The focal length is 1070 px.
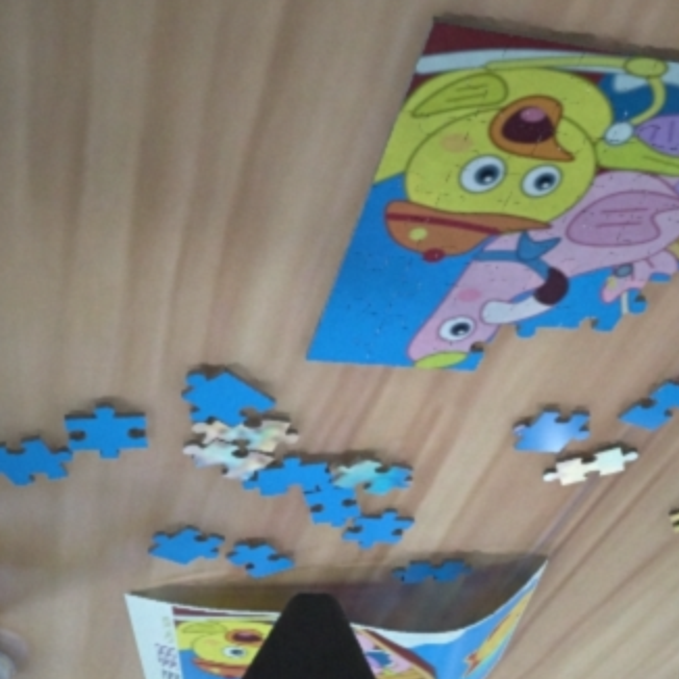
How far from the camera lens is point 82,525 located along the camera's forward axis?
0.326 metres

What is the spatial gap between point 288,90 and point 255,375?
0.091 m

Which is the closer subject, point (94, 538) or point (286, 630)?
point (286, 630)

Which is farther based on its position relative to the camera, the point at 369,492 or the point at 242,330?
the point at 369,492

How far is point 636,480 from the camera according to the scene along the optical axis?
13.58 inches

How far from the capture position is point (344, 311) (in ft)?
0.834

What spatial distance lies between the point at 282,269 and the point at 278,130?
41 millimetres

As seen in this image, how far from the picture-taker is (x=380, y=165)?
21.8cm

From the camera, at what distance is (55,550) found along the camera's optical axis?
337 mm

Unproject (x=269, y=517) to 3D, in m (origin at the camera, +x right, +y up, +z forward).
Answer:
(-0.022, -0.056, 0.336)

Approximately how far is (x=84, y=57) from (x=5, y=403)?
0.110 meters

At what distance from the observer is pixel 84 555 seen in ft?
1.121

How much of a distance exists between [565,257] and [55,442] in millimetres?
142

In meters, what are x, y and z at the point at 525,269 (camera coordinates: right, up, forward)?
(0.043, 0.016, 0.249)

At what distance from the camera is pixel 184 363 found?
0.876ft

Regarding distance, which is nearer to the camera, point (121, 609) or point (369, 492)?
point (369, 492)

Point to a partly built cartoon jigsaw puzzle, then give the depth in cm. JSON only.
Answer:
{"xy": [496, 240], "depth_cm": 24.0}

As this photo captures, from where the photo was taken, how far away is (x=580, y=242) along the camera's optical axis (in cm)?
24.3
